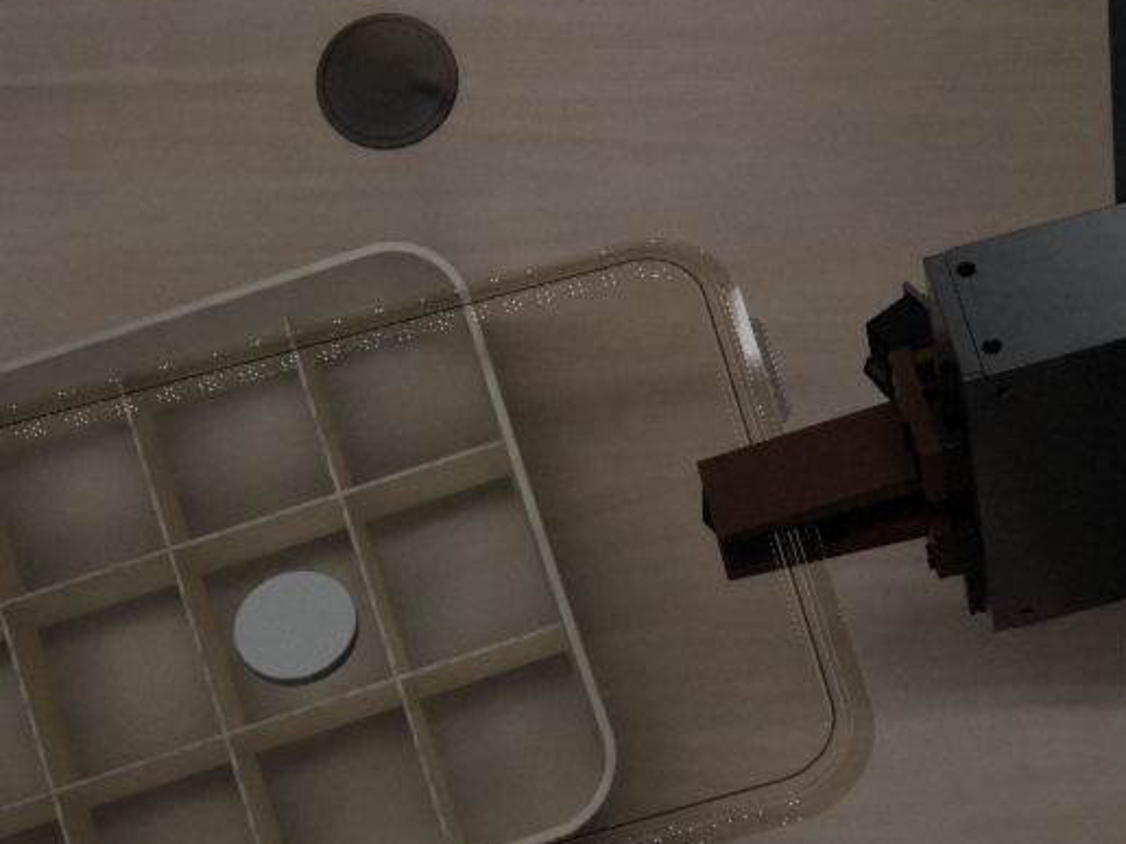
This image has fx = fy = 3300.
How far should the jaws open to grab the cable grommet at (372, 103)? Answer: Around 0.049m.
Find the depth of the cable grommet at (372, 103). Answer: Around 1.148m.
